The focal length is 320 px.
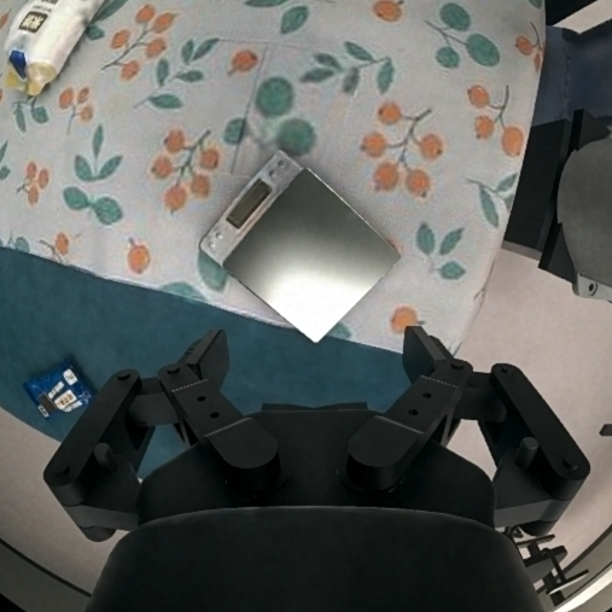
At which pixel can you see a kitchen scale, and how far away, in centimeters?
[290, 205], 22.3 centimeters

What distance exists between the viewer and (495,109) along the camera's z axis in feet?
0.665

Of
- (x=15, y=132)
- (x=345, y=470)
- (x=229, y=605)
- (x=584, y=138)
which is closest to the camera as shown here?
(x=229, y=605)

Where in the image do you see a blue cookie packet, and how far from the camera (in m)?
(48,389), 0.282 m

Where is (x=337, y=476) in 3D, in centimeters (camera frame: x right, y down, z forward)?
(0.7, 3.7, 6.3)

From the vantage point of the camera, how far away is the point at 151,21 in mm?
183

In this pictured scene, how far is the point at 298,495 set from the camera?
0.192 feet

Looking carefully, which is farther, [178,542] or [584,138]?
[584,138]

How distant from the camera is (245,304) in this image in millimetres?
265

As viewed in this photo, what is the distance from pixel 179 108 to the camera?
21.3cm

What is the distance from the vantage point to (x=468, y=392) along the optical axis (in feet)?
0.324

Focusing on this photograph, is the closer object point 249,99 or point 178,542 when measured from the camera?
point 178,542

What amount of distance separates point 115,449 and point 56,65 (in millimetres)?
338

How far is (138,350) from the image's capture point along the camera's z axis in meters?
0.285

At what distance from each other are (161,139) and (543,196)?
13.73 inches

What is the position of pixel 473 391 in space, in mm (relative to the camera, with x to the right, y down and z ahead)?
(58, 30, 98)

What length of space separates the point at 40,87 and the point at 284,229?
297 mm

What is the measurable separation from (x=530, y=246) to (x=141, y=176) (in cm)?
35.7

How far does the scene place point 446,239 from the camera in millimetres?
242
